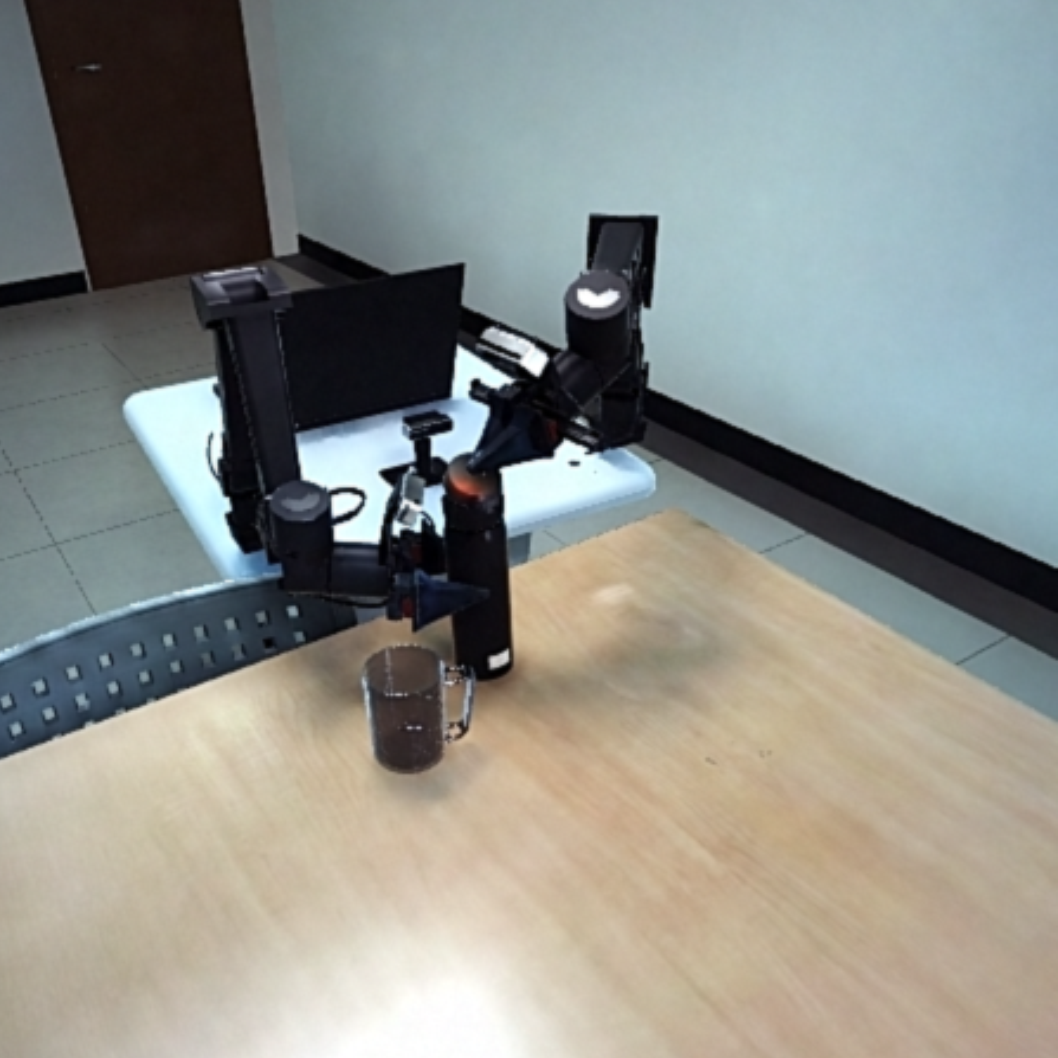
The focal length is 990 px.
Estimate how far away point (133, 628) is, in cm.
108.3
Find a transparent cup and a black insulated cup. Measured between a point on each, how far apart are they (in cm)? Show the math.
Transparent cup: pixel (415, 742), depth ≈ 91.6 cm
Black insulated cup: pixel (465, 519), depth ≈ 95.4 cm
Offset across the image ≈ 21.4 cm
Depth offset = 95.4 − 91.6 = 3.8 cm
Straight-line distance = √(offset across the image² + depth offset²) = √(21.4² + 3.8²) = 21.7 cm
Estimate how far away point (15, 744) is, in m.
1.04
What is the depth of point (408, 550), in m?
1.05
